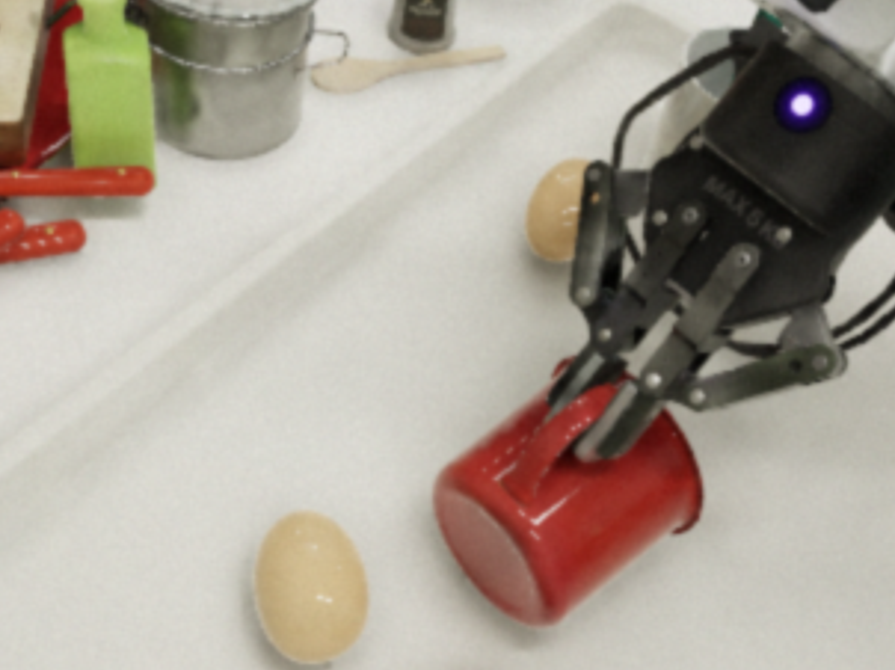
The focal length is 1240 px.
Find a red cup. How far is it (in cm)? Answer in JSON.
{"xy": [543, 520], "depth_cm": 47.8}
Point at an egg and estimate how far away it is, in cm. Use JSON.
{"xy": [330, 576], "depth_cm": 48.0}
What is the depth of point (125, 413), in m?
0.55
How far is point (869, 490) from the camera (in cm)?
61.6
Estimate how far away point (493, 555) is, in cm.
50.1
